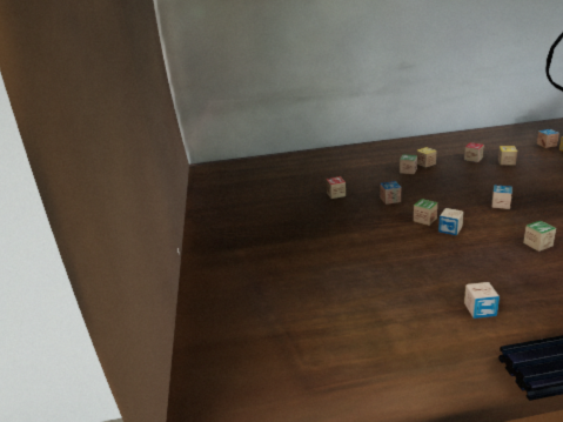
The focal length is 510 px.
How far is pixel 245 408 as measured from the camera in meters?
0.521

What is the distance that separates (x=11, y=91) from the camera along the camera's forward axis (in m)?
0.279

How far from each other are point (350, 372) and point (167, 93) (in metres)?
0.699

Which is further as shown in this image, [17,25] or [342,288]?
[342,288]

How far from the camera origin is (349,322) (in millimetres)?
625

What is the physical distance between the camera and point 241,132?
115.7 cm

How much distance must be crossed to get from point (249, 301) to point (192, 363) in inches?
4.94

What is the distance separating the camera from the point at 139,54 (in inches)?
29.23

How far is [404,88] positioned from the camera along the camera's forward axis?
1.164 meters

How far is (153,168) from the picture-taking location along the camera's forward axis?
2.338ft

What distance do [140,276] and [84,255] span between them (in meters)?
0.165

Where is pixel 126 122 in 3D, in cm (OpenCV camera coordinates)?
(-17.5, -10.0, 58.0)

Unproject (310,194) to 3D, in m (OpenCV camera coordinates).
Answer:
(0.056, -0.032, 0.970)

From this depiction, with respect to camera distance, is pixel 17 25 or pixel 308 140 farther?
pixel 308 140

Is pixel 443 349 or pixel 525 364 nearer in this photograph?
pixel 525 364

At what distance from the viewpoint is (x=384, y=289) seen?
2.227ft

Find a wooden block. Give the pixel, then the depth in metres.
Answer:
[488, 305], 0.602 metres

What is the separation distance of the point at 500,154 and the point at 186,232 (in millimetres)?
644
